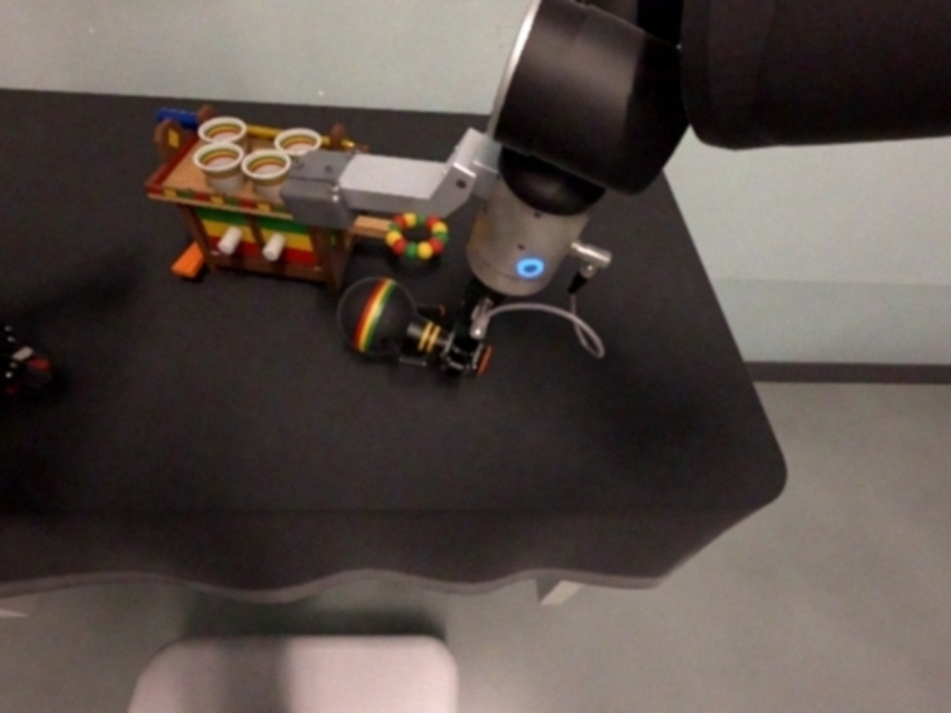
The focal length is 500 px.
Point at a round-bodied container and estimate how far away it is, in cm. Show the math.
Position in the image: (394, 324)
Endpoints: (377, 354), (408, 292)
Size in the image = sqrt((408 - 377)**2 + (354 - 292)**2) = 69 px
Physical size ~ 6.0 cm
Depth = focal length * physical size / size in the image = 500 * 6.0 / 69 = 43.5 cm
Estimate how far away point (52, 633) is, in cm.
96.0
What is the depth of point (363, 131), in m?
0.704
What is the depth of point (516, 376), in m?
0.481
